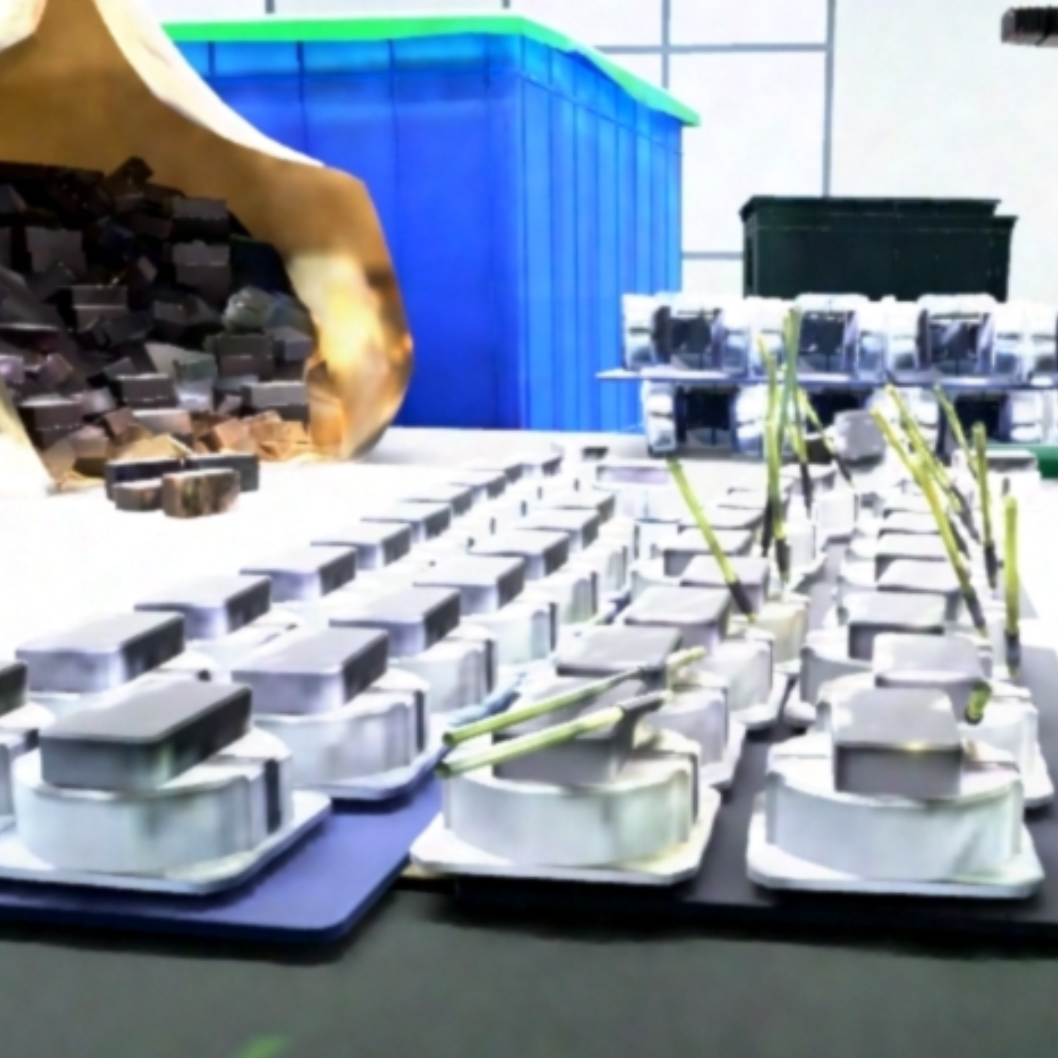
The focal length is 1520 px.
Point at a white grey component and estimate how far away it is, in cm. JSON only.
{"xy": [164, 778], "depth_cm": 25.8}
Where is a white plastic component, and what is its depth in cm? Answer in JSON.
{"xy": [984, 354], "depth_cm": 92.1}
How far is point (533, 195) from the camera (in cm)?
116.7
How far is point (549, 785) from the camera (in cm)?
26.1
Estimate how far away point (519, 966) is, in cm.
24.6
